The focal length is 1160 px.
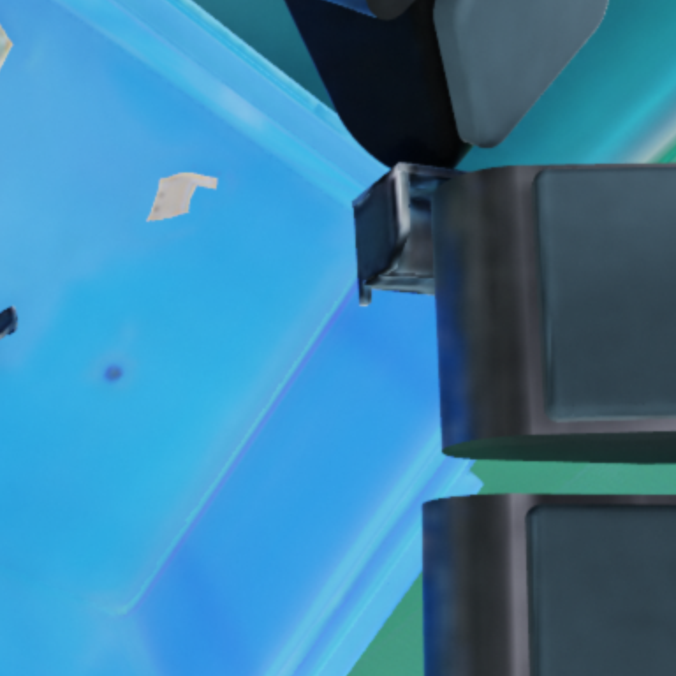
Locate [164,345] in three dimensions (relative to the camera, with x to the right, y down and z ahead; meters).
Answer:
(-0.036, 0.002, 0.240)

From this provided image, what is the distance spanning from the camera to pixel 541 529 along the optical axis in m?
0.10

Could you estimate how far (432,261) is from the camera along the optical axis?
11.5 centimetres

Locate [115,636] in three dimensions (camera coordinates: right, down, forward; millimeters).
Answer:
(-48, 64, 247)

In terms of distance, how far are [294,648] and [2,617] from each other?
60mm

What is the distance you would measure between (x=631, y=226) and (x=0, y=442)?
0.17 metres

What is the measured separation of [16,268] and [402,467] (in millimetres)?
82

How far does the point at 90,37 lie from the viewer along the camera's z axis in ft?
0.71

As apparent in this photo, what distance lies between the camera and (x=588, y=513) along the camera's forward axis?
0.10m

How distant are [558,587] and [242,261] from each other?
15.5cm

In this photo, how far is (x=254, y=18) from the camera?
0.758 ft

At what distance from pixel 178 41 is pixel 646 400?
0.303 ft

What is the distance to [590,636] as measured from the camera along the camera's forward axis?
0.09 meters

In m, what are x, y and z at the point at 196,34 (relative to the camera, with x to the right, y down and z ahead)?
(-0.019, -0.041, 0.163)

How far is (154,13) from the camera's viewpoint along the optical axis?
0.16 meters

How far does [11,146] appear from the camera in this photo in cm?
21.6

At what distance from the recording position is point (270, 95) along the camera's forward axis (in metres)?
0.17
